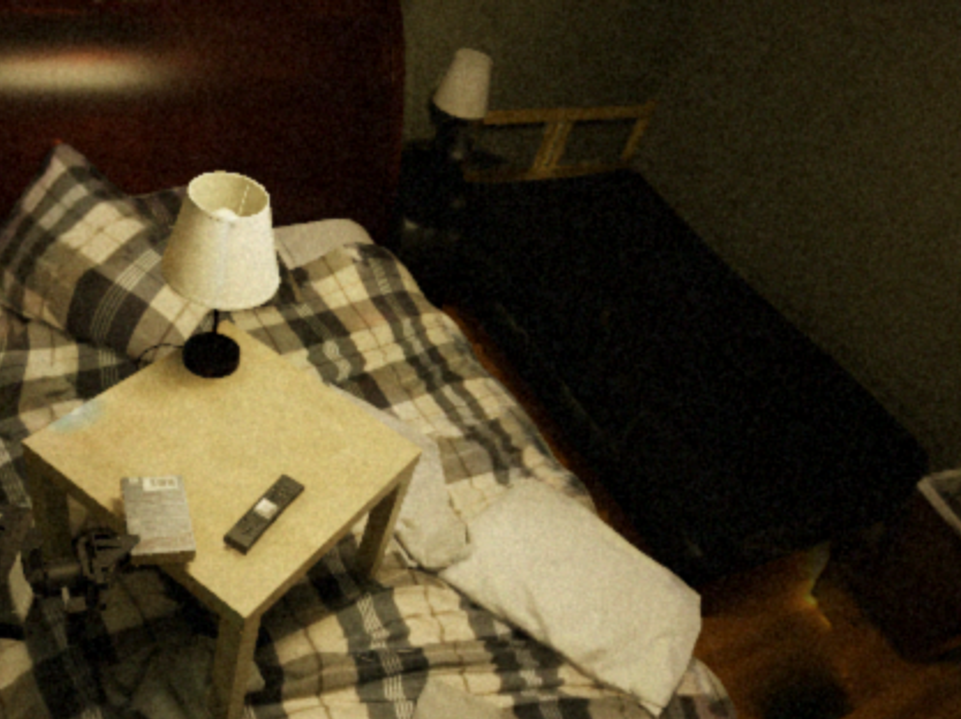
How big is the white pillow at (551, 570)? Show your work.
Real span ≈ 59.5 cm
Edge pixels: (472, 519), (690, 659)
Span in pixels = √((690 − 472)² + (659 − 519)²) = 259 px
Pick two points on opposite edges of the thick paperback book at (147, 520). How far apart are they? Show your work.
Real span ≈ 10.6 cm
Edge pixels: (124, 523), (188, 515)
Span in pixels = √((188 − 124)² + (523 − 515)²) = 64 px
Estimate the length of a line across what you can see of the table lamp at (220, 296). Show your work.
Real span ≈ 41.4 cm
Edge pixels: (220, 173), (220, 377)
Span in pixels = 377 − 173 = 204 px
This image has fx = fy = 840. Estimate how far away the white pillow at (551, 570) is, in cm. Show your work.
Distance from the camera = focal length × real span / span in pixels = 840 × 59.5 / 259 = 193.0 cm
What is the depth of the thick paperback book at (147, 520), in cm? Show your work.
Distance from the camera = focal length × real span / span in pixels = 840 × 10.6 / 64 = 139.1 cm
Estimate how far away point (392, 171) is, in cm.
297.6
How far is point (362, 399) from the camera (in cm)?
242.5
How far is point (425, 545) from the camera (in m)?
2.071
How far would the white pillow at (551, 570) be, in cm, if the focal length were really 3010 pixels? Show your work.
Distance from the camera = focal length × real span / span in pixels = 3010 × 59.5 / 259 = 691.5 cm
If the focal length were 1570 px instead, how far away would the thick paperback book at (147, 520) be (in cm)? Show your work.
Distance from the camera = focal length × real span / span in pixels = 1570 × 10.6 / 64 = 260.0 cm
